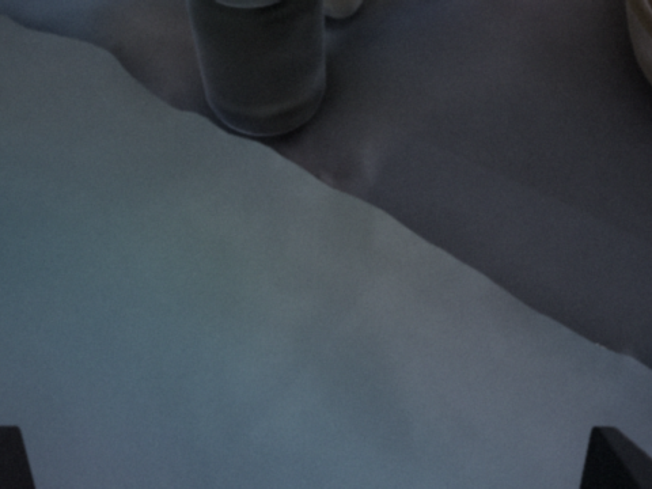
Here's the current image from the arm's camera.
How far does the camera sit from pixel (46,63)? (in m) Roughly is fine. ~0.36 m
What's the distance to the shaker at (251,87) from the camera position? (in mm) ~354 mm
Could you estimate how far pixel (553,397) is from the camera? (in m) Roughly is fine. ~0.24 m
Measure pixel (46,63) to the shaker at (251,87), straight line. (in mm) ~82 mm
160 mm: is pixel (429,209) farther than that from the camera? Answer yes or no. Yes
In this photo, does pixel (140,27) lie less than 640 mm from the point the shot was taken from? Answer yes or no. Yes
